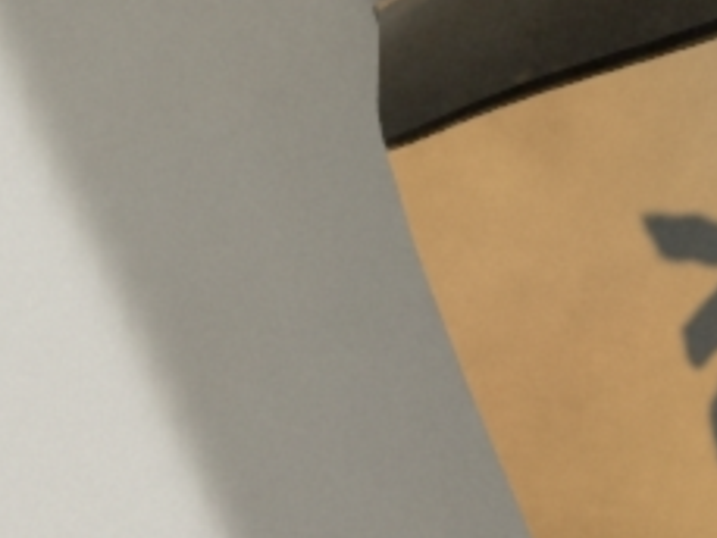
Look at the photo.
need distance the surface at (662, 104) to the surface at (364, 414)
Give it in inches. Digits only.
=> 5.2
need distance the surface at (455, 514) to the surface at (252, 192)
Give it in inches. Digits only.
=> 2.7
need distance the surface at (605, 211) to the surface at (324, 101)
Give it in inches. Digits only.
=> 4.1
Out of the surface at (605, 211) and the surface at (252, 192), which one is the farther away?
=> surface at (252, 192)
Tell which is farther away: the surface at (364, 414) or the surface at (662, 104).
=> surface at (364, 414)
Estimate the distance between the camera and the surface at (455, 514). Give it in inches. Digits only.
=> 9.6
